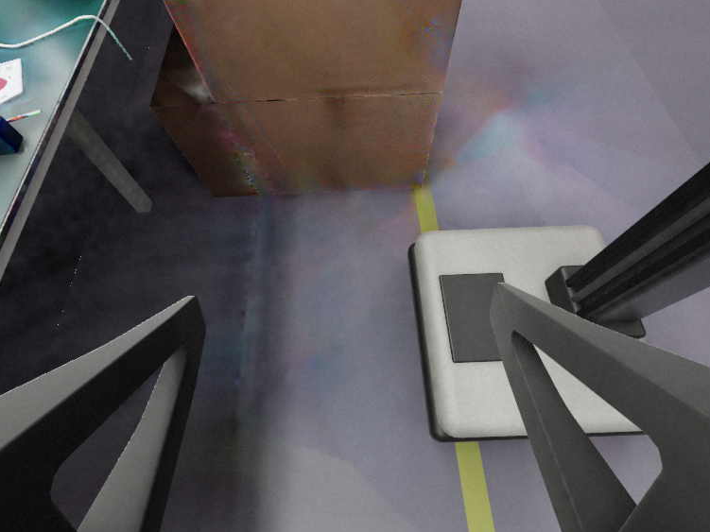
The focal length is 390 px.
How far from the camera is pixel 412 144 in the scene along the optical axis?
103.6cm

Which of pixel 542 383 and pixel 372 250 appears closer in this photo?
pixel 542 383

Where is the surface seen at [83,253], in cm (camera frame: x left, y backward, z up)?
(82.3, -116.0, 4.1)

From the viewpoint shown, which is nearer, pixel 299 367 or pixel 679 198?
pixel 679 198

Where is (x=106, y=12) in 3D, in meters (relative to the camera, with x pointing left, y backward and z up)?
(0.351, -0.512, 0.359)

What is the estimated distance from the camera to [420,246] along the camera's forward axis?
0.977 meters

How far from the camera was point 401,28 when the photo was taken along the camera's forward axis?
709 mm

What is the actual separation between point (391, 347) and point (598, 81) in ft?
4.352

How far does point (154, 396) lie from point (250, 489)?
95.3 centimetres

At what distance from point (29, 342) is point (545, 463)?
4.374 feet

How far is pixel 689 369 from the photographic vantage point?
6.7 centimetres

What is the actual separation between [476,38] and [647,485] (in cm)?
160.3

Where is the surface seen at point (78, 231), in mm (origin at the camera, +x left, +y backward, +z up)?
(866, -1192, 114)

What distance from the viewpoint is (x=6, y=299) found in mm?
1100

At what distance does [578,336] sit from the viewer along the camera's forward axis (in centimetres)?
8.1

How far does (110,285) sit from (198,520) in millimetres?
657

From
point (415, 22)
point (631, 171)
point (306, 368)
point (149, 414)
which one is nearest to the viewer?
point (149, 414)

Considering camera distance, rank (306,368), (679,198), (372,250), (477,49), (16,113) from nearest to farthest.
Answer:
(16,113) < (679,198) < (306,368) < (372,250) < (477,49)

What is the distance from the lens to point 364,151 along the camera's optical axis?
1.055 metres

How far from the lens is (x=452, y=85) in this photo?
1.463m

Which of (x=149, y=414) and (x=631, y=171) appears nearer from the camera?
(x=149, y=414)

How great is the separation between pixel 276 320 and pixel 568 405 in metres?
0.704

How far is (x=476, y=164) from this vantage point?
1.299m
